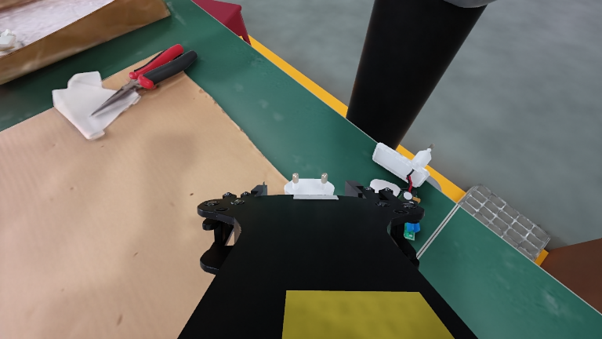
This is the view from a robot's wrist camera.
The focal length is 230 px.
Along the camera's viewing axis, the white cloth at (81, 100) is 31 centimetres out.
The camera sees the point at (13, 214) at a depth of 23 centimetres.
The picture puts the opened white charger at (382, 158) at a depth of 25 centimetres.
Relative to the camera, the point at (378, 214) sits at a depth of 8 centimetres.
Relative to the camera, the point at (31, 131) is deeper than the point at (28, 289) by 9 centimetres.
